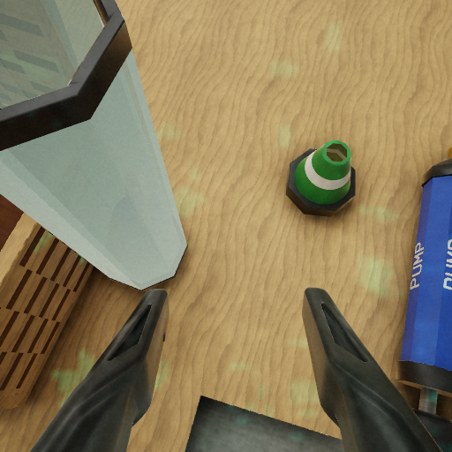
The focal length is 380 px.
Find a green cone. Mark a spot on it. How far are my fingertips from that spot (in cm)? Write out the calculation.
Where the fingertips would meet: pixel (239, 296), depth ≈ 9.5 cm
Green cone: pixel (328, 170), depth ≈ 16.9 cm
Forward = object depth − fingertip depth = 16.9 − 9.5 = 7.4 cm
Right of the fingertips ≈ 4.2 cm
Down from the fingertips ≈ -4.2 cm
Distance = √(forward² + right² + down²) = √(7.4² + 4.2² + (-4.2)²) = 9.5 cm
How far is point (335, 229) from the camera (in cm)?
19.2
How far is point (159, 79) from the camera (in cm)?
22.1
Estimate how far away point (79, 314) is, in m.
0.176
